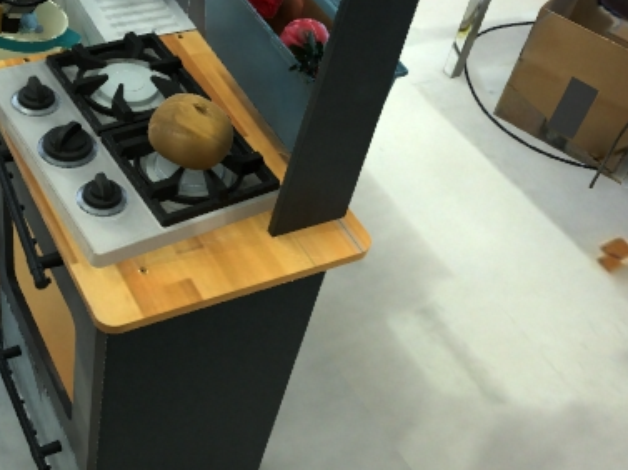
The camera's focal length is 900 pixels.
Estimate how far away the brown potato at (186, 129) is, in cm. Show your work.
Real size ≈ 8.3 cm
Edges: (154, 110), (227, 153)
Apparent size = √((227 - 154)² + (153 - 110)²) = 85 px
Depth = focal length · real size / apparent size = 900 · 8.3 / 85 = 87.9 cm
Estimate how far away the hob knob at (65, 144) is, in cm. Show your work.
Real size ≈ 5.0 cm
Edges: (46, 154), (87, 133)
Apparent size = √((87 - 46)² + (154 - 133)²) = 46 px
Depth = focal length · real size / apparent size = 900 · 5.0 / 46 = 97.8 cm
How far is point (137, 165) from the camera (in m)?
0.923
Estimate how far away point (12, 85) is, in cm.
98.5
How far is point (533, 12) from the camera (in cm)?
250.2
